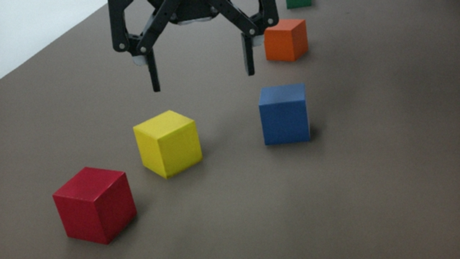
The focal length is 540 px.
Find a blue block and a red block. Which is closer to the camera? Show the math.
Blue block: pixel (284, 111), depth ≈ 57.0 cm
Red block: pixel (86, 206), depth ≈ 47.0 cm
Comparison: 47.0 < 57.0
Closer to the camera: red block
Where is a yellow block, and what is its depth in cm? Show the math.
Pixel: (162, 138)
Endpoints: (156, 115), (182, 171)
Apparent size = sqrt((182 - 156)^2 + (171 - 115)^2) = 62 px
Physical size ≈ 6.8 cm
Depth = focal length * physical size / apparent size = 540 * 6.8 / 62 = 59.2 cm
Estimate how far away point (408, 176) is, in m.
0.50
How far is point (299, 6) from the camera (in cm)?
106.1
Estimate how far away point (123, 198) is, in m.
0.50
